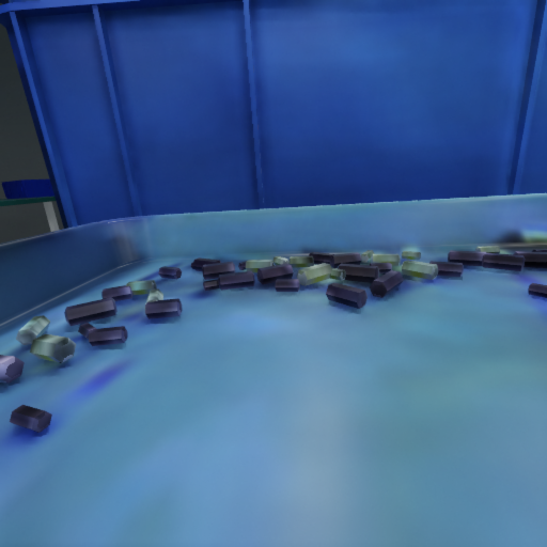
The camera sees the surface at <486, 264> at a depth of 10.3 centimeters.
Between the surface at <412, 47> and the surface at <45, 348>, the nearer to the camera turns out to be the surface at <45, 348>.
Seen from the camera, the surface at <496, 221> lies at a depth of 13.2 centimeters.
The distance from the camera to the surface at <201, 154> is 17.4 centimeters.
From the viewpoint of this photo, the surface at <127, 237> is 14.6 centimeters away.
In camera coordinates, the surface at <332, 270> has a depth of 10.1 centimeters.
Measured point to point, the surface at <412, 47> and the surface at <201, 154> are 12.2 centimeters apart.
